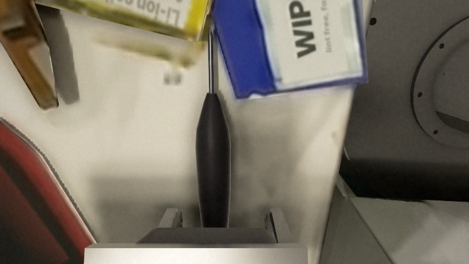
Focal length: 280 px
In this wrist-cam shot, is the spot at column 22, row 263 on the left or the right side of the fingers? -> left
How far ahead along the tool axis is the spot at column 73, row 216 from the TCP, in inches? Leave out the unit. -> 0.2
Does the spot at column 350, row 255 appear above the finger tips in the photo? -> no
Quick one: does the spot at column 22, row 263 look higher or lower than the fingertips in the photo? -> lower
